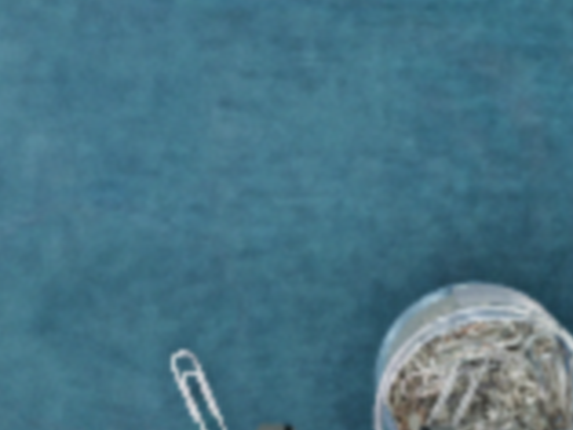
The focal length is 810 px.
1. Estimate the camera's range to the point at [56, 118]. Tell me briefly.
23.3 cm or so.
2. The point at [217, 380] and the point at [220, 362]: distance? Tell me briefly.
Estimated: 0.6 cm.
3. Camera-to-point at [509, 151] range? Tell me briefly.
The camera is 22.1 cm from the point at [509, 151].
4. Distance of the point at [60, 67] from the lens? Tell me briefly.
Around 23.2 cm.
5. How far does the point at [220, 362] lie from the point of view of this shot? Tell me briefly.
Maybe 23.6 cm.
6. how far away is the point at [385, 143] from the point at [56, 118]
Tell me briefly.
About 8.9 cm, straight-line.
